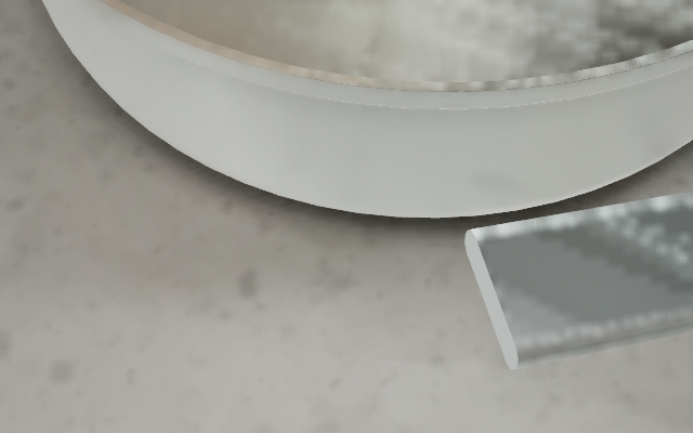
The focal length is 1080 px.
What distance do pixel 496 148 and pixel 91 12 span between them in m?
0.084

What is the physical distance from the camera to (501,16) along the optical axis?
0.272m

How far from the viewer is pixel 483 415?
22.8 cm

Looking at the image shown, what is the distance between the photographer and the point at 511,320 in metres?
0.117

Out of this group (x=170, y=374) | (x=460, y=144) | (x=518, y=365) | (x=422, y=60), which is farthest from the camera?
(x=422, y=60)

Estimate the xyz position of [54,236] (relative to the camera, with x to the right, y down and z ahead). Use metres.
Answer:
(-0.067, 0.005, 0.248)

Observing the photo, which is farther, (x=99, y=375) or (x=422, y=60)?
(x=422, y=60)

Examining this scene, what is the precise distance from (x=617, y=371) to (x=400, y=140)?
2.83 inches

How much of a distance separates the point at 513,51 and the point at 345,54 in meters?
0.041

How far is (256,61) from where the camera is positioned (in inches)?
7.41

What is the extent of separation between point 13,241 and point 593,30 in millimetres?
149

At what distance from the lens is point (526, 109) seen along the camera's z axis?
19.9 cm

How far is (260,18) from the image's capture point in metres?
0.272

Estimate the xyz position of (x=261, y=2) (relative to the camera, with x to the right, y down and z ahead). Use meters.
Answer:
(-0.022, -0.054, 0.275)

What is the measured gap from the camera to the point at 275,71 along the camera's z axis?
0.615 feet

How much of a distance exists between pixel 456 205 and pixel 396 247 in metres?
0.021

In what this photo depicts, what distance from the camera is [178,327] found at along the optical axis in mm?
237

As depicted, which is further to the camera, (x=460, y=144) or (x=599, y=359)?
(x=599, y=359)

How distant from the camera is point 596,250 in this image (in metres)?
0.124

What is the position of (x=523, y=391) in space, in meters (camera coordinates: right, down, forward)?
(0.038, 0.037, 0.230)

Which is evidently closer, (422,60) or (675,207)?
(675,207)

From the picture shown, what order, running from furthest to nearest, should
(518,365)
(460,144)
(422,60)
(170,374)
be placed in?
(422,60)
(170,374)
(460,144)
(518,365)
